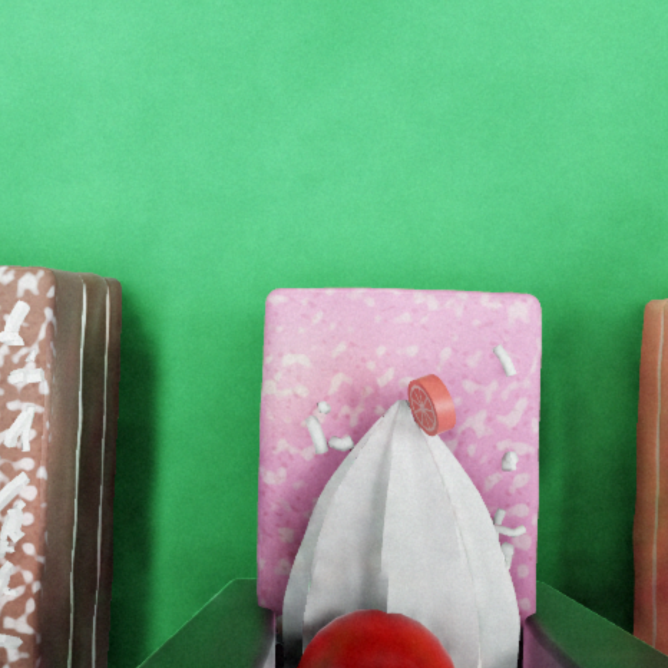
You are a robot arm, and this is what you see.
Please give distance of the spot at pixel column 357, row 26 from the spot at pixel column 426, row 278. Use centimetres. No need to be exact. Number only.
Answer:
3
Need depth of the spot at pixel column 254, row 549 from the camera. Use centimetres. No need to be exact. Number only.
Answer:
14
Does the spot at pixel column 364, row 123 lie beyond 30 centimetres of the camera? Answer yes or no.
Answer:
No
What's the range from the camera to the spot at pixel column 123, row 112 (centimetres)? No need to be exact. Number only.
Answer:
13
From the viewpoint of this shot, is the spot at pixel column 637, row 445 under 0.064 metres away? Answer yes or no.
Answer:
No
